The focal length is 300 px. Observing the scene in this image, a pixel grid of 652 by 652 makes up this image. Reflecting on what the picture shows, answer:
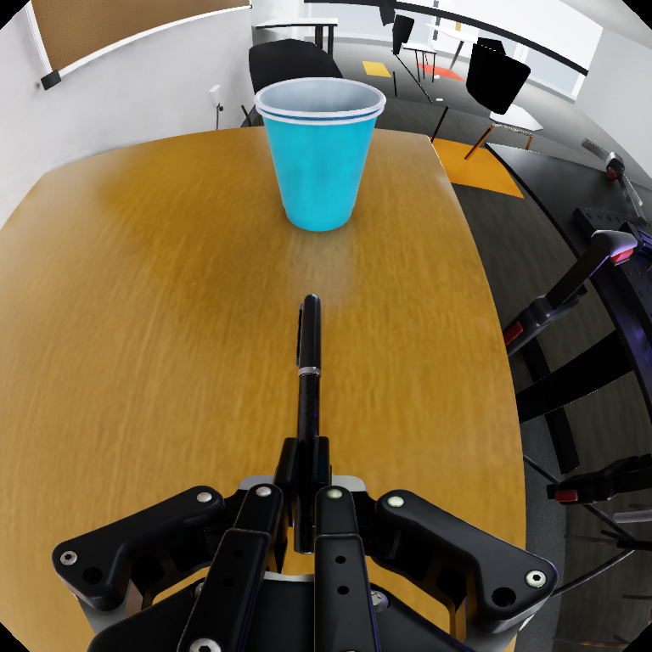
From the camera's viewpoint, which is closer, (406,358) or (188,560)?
(188,560)

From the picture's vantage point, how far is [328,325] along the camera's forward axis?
0.734 feet

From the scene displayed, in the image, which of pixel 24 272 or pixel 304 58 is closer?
pixel 24 272

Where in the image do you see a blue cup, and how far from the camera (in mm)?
[334, 123], 163 mm

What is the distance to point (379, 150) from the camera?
351 millimetres

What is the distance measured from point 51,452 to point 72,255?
0.22 m

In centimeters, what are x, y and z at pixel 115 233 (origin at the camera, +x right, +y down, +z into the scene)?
(-23.9, -10.5, 27.5)

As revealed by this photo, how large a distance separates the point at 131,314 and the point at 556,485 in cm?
44.9

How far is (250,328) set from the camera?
0.22 metres

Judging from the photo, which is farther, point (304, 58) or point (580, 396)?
point (304, 58)

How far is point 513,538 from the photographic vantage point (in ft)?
0.48

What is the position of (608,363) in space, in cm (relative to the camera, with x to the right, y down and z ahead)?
(37.9, 5.1, 28.0)

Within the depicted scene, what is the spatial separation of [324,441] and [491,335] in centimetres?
17.4

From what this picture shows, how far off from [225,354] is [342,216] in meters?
0.16

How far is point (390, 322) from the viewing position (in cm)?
22.6

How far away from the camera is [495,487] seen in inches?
6.53

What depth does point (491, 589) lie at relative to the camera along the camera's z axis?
1.63 inches

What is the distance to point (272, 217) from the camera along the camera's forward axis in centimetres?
27.9
